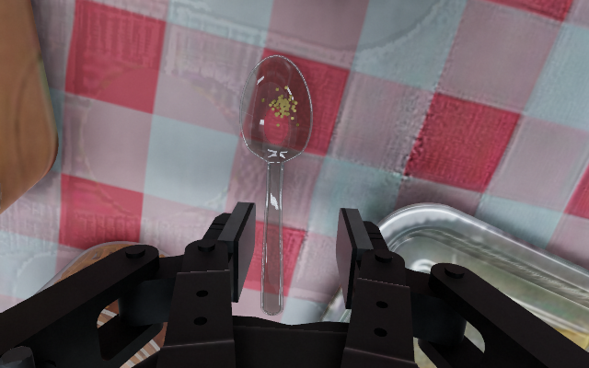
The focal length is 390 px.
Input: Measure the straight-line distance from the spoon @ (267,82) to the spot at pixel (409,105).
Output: 6.5 centimetres
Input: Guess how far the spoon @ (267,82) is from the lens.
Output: 16.9 centimetres
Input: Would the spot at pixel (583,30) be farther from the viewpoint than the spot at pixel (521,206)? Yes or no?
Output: no
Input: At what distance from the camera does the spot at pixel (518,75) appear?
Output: 17.0 centimetres
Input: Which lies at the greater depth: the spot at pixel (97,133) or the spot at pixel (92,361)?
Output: the spot at pixel (97,133)
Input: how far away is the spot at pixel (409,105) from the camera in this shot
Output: 17.5 centimetres
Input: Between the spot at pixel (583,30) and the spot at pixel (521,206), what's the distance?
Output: 8.1 centimetres
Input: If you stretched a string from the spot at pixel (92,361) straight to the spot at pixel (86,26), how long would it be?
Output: 14.1 centimetres
